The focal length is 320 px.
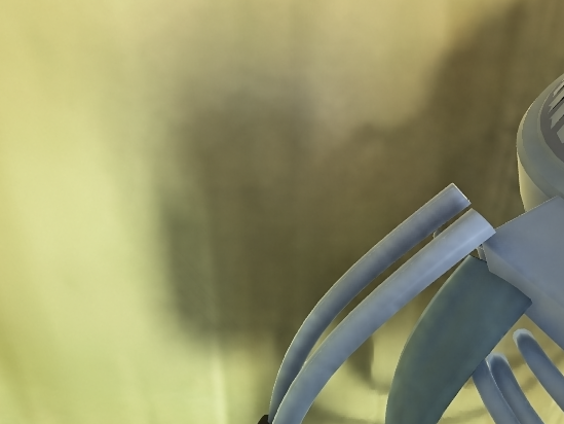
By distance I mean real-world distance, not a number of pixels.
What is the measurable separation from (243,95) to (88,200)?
71 mm

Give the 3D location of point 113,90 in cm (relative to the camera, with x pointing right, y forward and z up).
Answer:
(-5.7, 11.6, 4.2)

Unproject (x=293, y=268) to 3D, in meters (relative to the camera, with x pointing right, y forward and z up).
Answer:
(0.005, 0.141, -0.024)

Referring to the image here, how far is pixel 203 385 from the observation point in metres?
0.163

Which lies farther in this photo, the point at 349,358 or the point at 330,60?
the point at 349,358

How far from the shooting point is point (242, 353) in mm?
157

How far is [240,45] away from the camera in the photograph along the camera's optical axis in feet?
0.366

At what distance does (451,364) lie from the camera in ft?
0.198

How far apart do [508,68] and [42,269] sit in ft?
0.648

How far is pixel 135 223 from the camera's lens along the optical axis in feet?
0.437

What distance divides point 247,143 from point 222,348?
0.316ft

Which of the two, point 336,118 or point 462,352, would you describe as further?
point 336,118

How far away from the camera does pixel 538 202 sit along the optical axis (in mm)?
59

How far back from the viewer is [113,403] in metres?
0.165

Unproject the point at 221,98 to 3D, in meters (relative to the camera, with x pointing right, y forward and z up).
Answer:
(-0.021, 0.117, 0.040)

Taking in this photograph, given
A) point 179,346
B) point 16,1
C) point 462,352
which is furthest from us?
point 179,346

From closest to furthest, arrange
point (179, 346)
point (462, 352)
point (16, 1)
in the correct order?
1. point (462, 352)
2. point (16, 1)
3. point (179, 346)

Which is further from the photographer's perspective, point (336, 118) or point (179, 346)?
point (179, 346)

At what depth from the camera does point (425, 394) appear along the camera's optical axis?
0.066 m

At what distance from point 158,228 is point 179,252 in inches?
0.50

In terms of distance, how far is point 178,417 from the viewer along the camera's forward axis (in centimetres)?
16.9

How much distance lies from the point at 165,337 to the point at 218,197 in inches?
2.81
